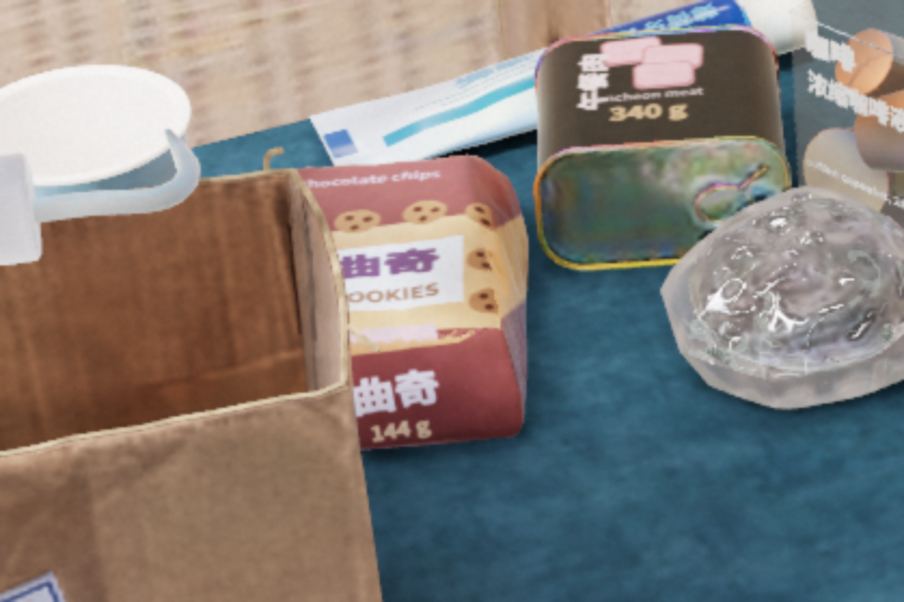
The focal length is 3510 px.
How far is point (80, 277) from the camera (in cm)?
106.2
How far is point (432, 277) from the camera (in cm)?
120.8
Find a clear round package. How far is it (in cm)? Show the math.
Position in the image: (807, 294)
Edges: (870, 207), (899, 379)
Apparent span = sqrt((899 - 870)**2 + (379 - 207)**2) = 174 px
True span ~ 6.3 cm
Distance = focal length * true span / apparent span = 3510 * 6.3 / 174 = 127.1 cm
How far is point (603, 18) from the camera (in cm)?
205.7
